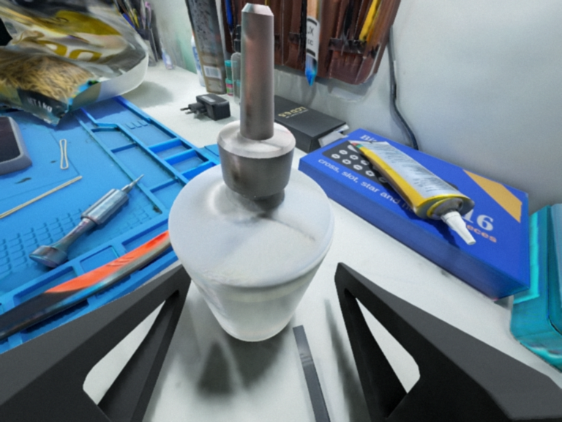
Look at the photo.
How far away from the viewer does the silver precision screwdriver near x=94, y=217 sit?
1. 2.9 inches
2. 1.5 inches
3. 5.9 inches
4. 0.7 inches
3. 5.9 inches
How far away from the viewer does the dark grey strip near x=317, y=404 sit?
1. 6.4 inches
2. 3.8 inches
2. 3.8 inches
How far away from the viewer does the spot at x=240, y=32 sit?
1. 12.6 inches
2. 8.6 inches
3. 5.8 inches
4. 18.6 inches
1. 12.6 inches
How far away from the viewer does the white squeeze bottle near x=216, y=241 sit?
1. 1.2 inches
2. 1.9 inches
2. 1.9 inches
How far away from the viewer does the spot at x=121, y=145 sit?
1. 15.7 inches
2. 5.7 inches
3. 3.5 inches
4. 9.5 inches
4. 9.5 inches
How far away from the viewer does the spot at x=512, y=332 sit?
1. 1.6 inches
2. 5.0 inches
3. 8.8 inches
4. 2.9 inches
2. 5.0 inches
